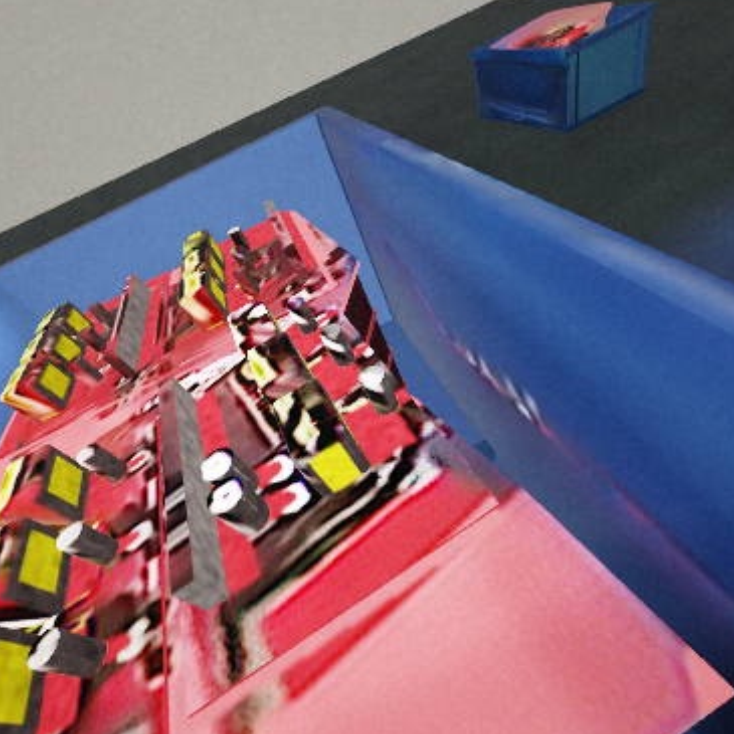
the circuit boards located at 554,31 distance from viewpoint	1319 millimetres
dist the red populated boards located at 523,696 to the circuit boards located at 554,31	1828 millimetres
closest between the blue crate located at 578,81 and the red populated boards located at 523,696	the red populated boards
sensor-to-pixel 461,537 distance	142 millimetres
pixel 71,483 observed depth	215 millimetres
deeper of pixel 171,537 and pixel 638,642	pixel 171,537
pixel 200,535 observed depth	160 millimetres
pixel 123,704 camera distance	142 millimetres
